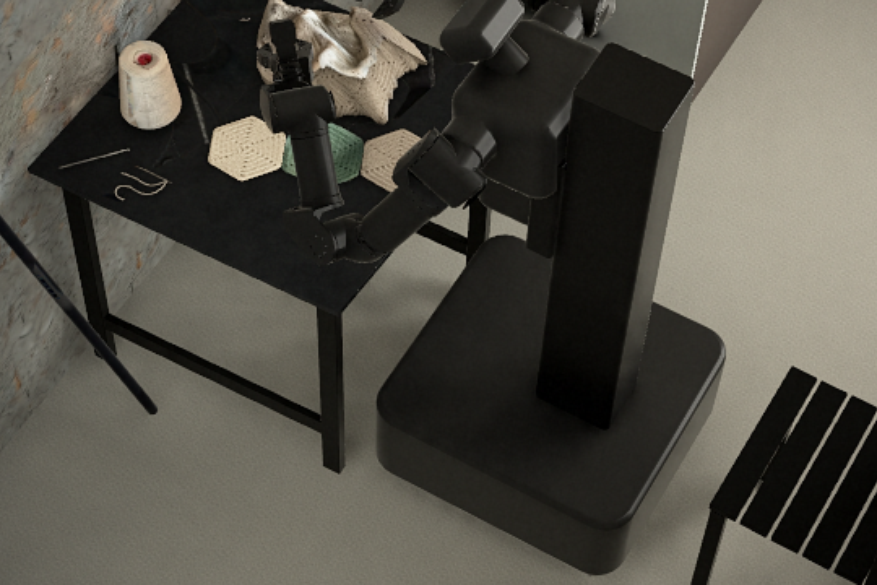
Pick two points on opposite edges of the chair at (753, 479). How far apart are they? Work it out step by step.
True span ≈ 13.2 cm
Edge pixels: (731, 467), (787, 499)
Apparent span = √((787 - 731)² + (499 - 467)²) = 64 px
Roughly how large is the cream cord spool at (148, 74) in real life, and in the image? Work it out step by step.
True span ≈ 18.4 cm
Edge pixels: (147, 40), (152, 128)
Apparent span = √((152 - 147)² + (128 - 40)²) = 88 px
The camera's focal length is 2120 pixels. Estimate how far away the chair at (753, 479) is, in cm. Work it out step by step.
Depth = focal length · true span / apparent span = 2120 · 13.2 / 64 = 437.2 cm
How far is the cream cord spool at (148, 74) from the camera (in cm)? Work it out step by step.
Depth = focal length · true span / apparent span = 2120 · 18.4 / 88 = 443.3 cm
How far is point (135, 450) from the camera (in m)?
4.85
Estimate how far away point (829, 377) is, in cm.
503.0
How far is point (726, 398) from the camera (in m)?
4.99
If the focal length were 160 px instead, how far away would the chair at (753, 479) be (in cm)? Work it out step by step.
Depth = focal length · true span / apparent span = 160 · 13.2 / 64 = 33.0 cm
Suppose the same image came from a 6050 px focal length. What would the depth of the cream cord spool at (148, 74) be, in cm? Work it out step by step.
Depth = focal length · true span / apparent span = 6050 · 18.4 / 88 = 1265.0 cm
